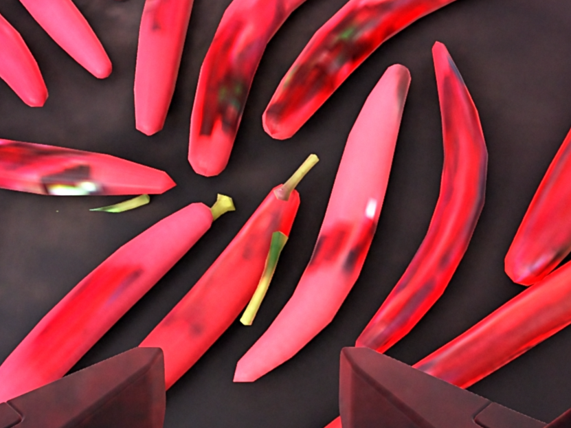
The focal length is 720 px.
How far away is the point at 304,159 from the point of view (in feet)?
0.776

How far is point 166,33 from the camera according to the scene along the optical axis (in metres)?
0.241

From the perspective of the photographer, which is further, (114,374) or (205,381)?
(205,381)

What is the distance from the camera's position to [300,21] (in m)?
0.258

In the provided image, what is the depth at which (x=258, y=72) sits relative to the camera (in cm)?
25.0

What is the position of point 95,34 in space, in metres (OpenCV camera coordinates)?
(-0.068, -0.064, 0.260)

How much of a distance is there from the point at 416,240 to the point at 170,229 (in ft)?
0.247

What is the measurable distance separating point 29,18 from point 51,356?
0.433ft

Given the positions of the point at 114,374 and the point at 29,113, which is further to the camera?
the point at 29,113

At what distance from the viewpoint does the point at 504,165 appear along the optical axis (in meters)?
0.232

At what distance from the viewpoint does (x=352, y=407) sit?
3.82 inches

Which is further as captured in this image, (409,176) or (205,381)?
(409,176)

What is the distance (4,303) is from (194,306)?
0.065 m

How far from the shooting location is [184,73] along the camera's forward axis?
25.2 cm

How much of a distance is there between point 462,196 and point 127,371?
145mm

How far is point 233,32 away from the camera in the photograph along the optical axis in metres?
0.236

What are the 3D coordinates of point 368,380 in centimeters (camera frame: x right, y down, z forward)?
(1.0, 2.1, 9.0)

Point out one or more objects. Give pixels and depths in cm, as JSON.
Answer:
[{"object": "loose chili", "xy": [433, 251], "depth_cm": 20.9}]
